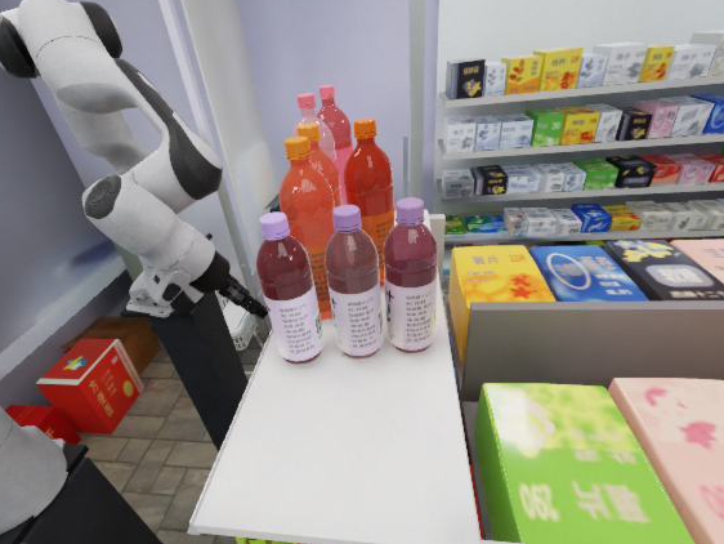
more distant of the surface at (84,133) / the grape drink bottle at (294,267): the surface at (84,133)
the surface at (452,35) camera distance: 1.90 meters
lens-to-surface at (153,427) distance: 2.17 meters
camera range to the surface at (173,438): 2.10 meters
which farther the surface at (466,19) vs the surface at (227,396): the surface at (466,19)
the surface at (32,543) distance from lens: 0.56 meters
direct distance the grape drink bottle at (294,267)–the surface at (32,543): 0.65 meters
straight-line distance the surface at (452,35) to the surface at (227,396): 1.99 meters
